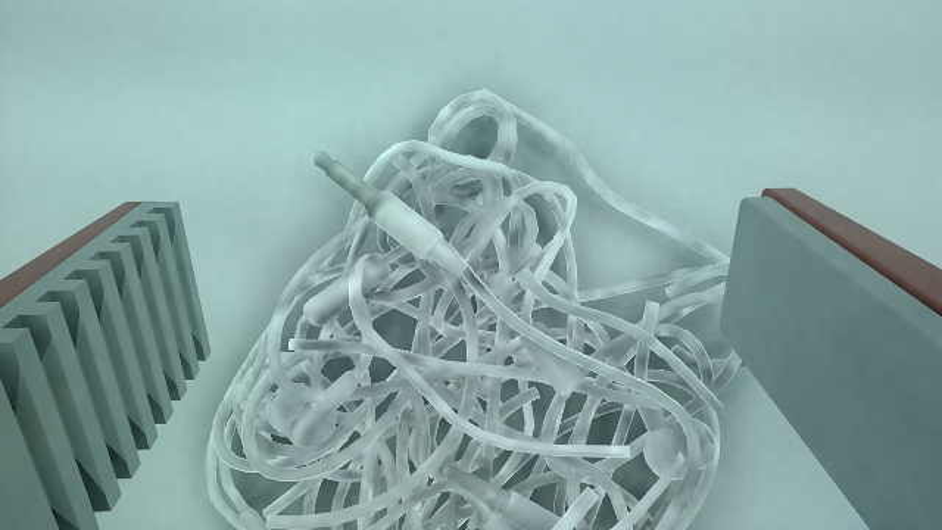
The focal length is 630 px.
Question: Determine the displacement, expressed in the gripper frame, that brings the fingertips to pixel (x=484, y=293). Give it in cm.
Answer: 0 cm right, then 2 cm down, then 3 cm forward

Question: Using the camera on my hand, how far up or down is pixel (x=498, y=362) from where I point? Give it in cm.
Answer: 4 cm down

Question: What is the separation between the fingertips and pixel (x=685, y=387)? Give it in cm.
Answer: Around 7 cm

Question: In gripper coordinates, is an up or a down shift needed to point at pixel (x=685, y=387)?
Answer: Down

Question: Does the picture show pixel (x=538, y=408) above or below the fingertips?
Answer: Below

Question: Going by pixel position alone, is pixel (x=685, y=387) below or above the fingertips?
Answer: Below

